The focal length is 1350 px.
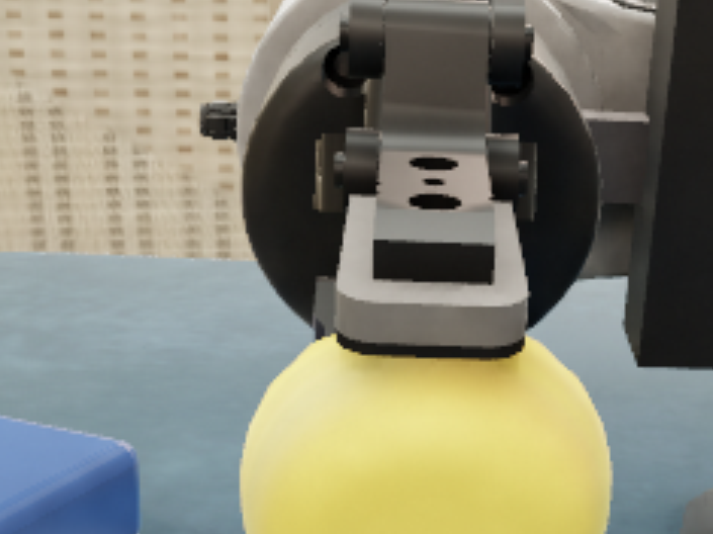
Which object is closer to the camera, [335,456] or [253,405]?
[335,456]

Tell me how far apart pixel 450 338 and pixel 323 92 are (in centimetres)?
12.6

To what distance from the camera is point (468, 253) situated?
0.506 ft

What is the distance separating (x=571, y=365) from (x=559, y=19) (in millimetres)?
440

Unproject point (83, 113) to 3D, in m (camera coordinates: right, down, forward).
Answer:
(-0.217, -0.122, 1.112)

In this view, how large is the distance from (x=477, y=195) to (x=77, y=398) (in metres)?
0.551

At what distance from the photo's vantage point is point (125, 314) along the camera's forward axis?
838 millimetres

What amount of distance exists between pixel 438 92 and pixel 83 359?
0.593 metres

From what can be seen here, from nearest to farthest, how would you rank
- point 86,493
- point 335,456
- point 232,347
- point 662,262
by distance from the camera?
point 335,456 < point 662,262 < point 86,493 < point 232,347

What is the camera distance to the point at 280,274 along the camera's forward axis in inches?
11.13

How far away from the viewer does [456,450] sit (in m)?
0.148

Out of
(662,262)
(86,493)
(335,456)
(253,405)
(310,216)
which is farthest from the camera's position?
(253,405)

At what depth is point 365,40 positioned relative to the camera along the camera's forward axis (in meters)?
0.185

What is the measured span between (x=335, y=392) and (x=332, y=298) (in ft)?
0.321

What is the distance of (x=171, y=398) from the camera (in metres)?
0.686

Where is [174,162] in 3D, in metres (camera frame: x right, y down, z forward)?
(-0.146, -0.085, 1.119)

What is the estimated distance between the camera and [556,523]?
151 millimetres

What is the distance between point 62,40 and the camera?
1099 mm

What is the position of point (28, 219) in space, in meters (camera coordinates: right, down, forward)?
(-0.265, -0.038, 1.135)

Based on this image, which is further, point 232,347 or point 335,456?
point 232,347

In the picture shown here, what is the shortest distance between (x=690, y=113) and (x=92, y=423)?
16.82 inches

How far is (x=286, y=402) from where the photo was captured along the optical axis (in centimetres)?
15.9
